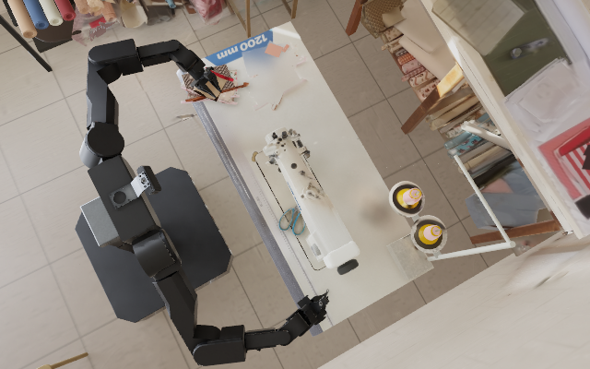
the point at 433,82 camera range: 8 feet
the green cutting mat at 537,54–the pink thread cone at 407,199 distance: 3 feet
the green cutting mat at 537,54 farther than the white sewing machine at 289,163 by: 1 foot
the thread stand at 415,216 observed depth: 5 feet
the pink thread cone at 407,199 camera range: 5 feet
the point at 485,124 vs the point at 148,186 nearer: the point at 148,186
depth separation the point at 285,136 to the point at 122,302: 2 feet
